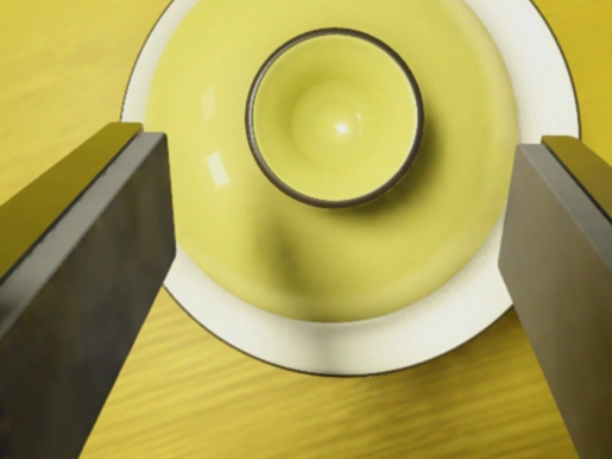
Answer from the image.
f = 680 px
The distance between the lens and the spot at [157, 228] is 0.082 meters.
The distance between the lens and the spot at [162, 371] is 0.198 meters.
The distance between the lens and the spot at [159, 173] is 0.082 meters.
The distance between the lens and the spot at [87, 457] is 0.199 meters.
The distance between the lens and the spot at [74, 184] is 0.066 meters.
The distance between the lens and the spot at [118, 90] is 0.204 meters.
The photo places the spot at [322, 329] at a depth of 0.139 meters.
